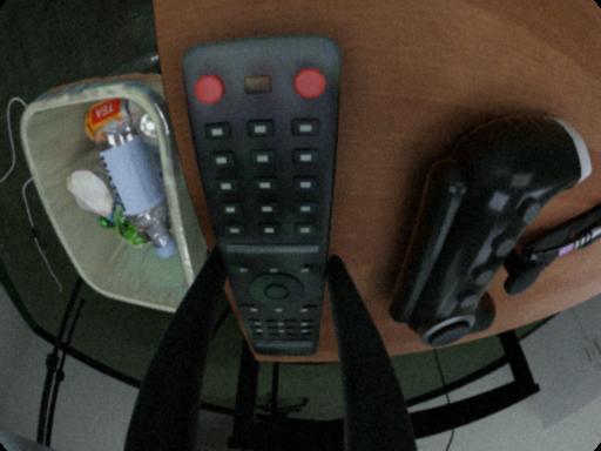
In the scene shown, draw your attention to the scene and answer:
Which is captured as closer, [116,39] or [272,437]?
[272,437]

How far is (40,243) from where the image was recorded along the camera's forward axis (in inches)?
30.80

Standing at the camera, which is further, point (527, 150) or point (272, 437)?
point (272, 437)

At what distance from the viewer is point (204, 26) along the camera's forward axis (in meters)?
0.065

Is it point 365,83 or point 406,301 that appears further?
point 406,301

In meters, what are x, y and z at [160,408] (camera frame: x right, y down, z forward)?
(-0.040, 0.051, 0.051)

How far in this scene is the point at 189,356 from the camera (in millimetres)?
68

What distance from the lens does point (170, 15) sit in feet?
0.197

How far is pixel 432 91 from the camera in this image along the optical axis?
0.079 meters

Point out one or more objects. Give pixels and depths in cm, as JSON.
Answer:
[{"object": "dark grey remote control", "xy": [234, 91], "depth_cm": 6.1}, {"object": "bottle", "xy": [130, 149], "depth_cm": 23.0}, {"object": "black game controller", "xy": [432, 285], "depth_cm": 11.2}]

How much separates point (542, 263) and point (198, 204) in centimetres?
21.7

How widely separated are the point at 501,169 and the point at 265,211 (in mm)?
86

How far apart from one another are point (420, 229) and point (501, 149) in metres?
0.049

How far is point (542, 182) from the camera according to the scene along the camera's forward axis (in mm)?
65

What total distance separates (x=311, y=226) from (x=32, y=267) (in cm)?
184.5

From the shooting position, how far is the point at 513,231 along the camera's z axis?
78mm

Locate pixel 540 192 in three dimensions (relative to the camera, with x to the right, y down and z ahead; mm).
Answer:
(92, -13, 67)

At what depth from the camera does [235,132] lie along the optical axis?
6.8 centimetres
